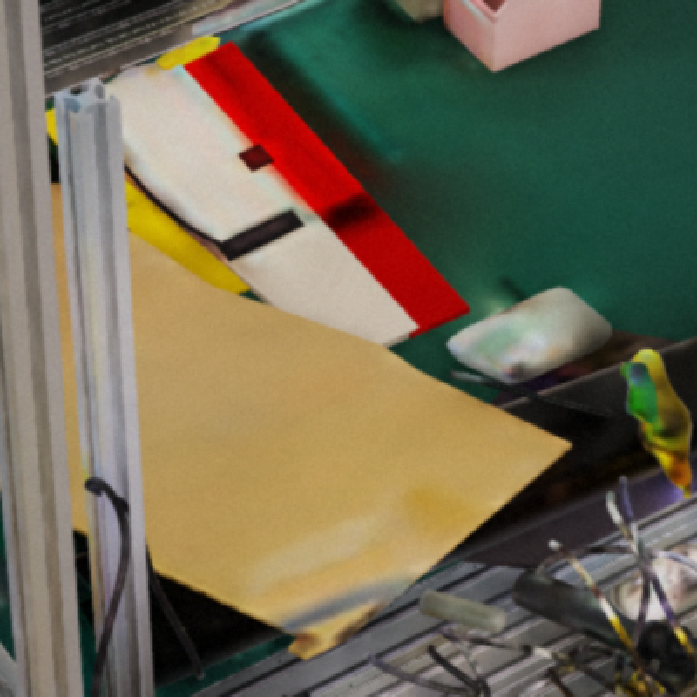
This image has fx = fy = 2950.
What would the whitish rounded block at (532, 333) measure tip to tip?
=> 0.12 m.
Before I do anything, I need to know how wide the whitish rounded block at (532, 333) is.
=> 0.06 m.
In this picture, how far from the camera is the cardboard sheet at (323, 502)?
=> 2.28 m.
